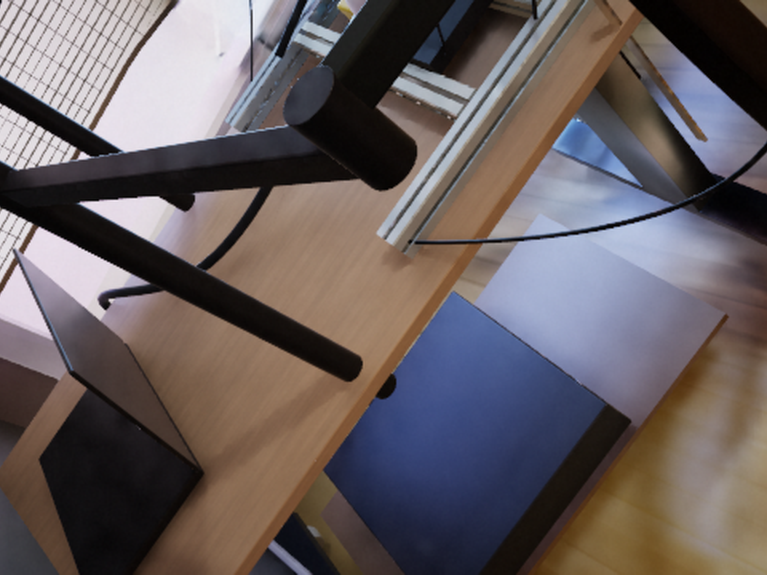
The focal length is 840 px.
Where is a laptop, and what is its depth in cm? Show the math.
Location: (119, 427)
Edges: (56, 282), (150, 549)
Apparent size = sqrt((150 - 56)^2 + (549 - 282)^2) = 283 px
Real size: about 39.2 cm
Depth = focal length * real size / apparent size = 840 * 39.2 / 283 = 116.4 cm
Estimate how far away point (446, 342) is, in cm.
161.8
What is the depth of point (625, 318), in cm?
148.5
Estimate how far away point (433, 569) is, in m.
1.427
